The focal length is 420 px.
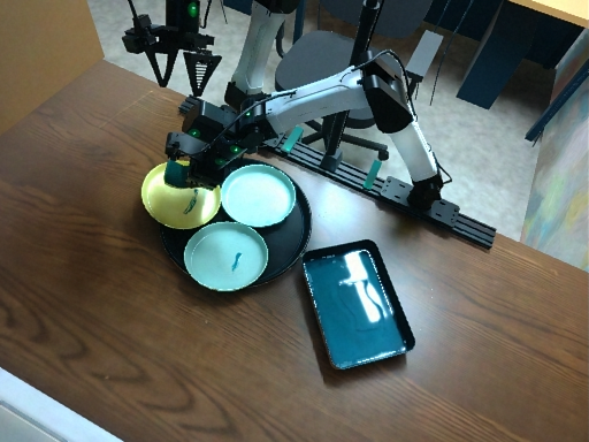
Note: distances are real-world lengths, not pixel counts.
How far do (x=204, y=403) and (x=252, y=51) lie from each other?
0.746m

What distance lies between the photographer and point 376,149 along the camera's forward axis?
206.0 centimetres

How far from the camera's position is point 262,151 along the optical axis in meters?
1.142

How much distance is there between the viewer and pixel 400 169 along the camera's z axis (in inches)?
83.42

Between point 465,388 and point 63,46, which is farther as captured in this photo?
point 63,46

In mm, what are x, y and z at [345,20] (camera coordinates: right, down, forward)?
(215, -844, 1763)

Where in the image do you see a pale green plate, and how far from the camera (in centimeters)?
[205, 259], 94.2 centimeters

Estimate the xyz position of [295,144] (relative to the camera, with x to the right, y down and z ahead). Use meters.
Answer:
(0.002, -0.208, 1.141)

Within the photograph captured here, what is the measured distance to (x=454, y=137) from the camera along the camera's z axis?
2271mm

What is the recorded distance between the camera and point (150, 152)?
1103 millimetres

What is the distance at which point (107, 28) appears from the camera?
96.62 inches

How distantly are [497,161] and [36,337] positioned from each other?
2168mm

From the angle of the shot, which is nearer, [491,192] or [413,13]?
[413,13]

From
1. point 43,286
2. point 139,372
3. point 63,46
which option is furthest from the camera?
point 63,46

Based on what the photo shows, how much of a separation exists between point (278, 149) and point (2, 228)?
0.681 metres

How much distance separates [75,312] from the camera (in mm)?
873

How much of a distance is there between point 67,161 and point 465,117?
2054 mm

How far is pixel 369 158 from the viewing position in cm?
213.8
